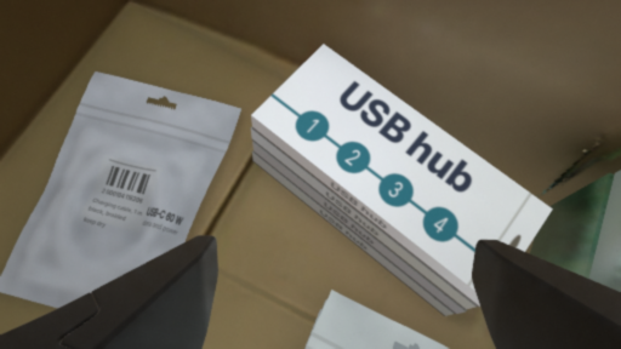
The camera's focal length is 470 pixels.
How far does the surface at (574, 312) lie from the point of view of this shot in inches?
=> ~2.8 inches
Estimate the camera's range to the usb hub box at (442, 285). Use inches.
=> ~10.8 inches
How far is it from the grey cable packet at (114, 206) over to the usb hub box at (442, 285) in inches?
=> ~8.5 inches
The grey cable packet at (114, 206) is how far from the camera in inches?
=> ~12.4 inches
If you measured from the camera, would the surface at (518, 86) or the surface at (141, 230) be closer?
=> the surface at (518, 86)
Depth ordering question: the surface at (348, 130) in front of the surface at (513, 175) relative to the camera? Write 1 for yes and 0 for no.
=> 1
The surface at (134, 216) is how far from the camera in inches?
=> ~12.4 inches
